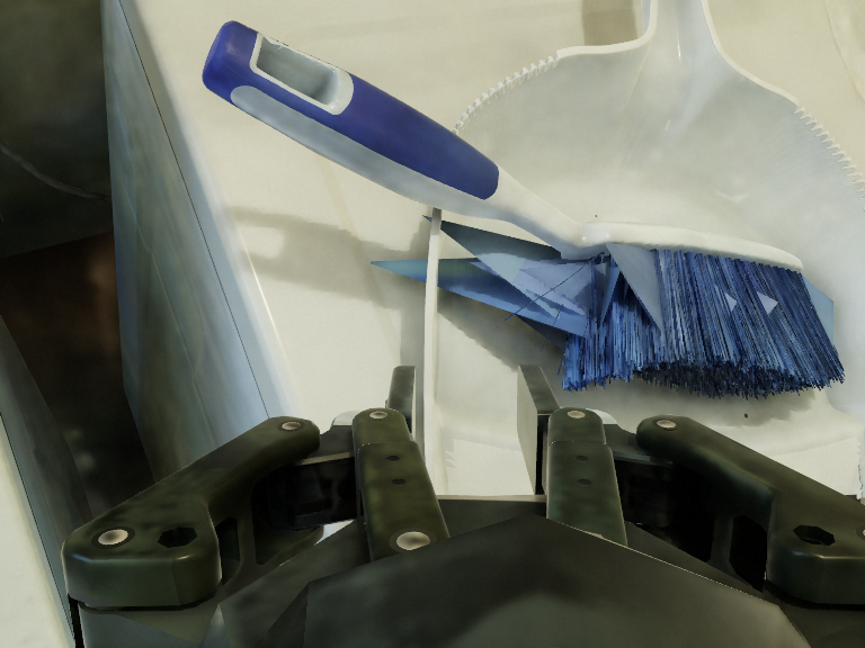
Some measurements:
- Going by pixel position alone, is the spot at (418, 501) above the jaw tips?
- No
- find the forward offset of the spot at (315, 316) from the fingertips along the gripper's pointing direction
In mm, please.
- 81 millimetres
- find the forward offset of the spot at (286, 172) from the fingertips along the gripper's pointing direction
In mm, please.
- 110 millimetres
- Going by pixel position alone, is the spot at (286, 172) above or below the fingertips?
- Above
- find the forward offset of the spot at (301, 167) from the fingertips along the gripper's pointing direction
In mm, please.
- 114 millimetres
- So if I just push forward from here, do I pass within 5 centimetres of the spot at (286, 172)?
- No
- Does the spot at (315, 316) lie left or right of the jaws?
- Left
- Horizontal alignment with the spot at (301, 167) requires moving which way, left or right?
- Left
